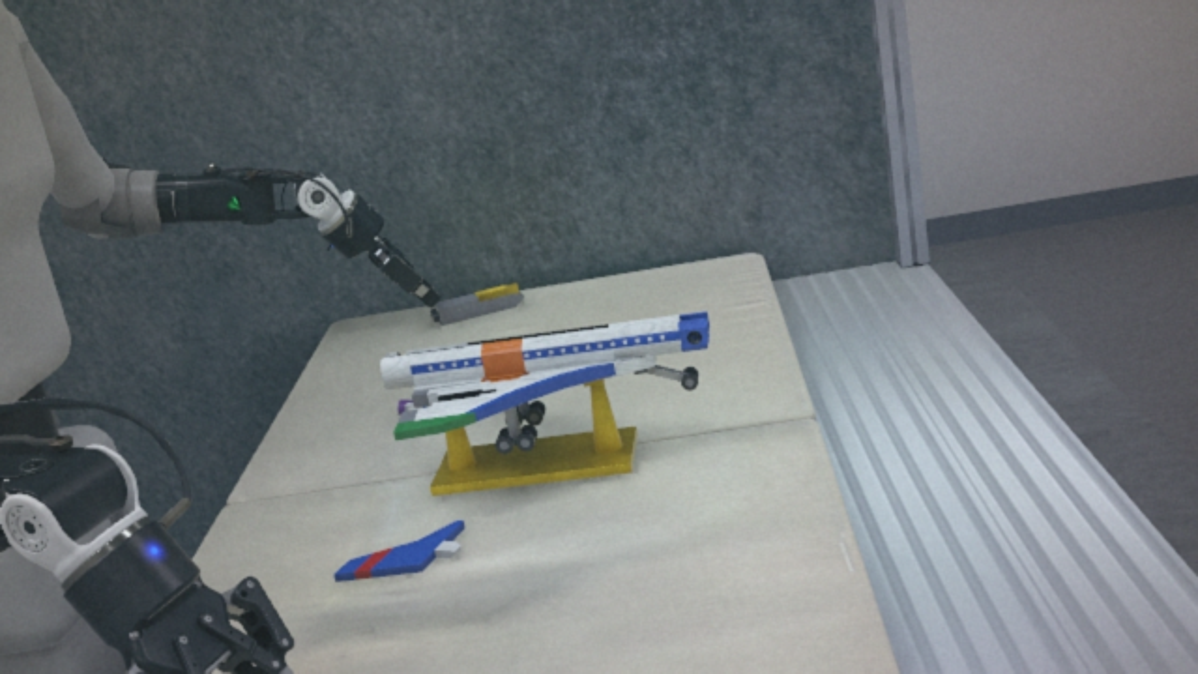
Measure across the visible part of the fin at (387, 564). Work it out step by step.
Actual size ≈ 9.9 cm
Opposite edges: (347, 580), (453, 541)
Size in the image = √((453 − 347)² + (580 − 541)²) = 113 px
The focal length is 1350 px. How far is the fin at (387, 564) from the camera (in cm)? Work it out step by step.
Depth = focal length × actual size / size in the image = 1350 × 9.9 / 113 = 118.3 cm
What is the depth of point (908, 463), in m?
1.323
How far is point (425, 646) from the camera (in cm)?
106.3
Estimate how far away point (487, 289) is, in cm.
196.9
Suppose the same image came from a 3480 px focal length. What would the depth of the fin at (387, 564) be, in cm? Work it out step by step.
Depth = focal length × actual size / size in the image = 3480 × 9.9 / 113 = 304.9 cm
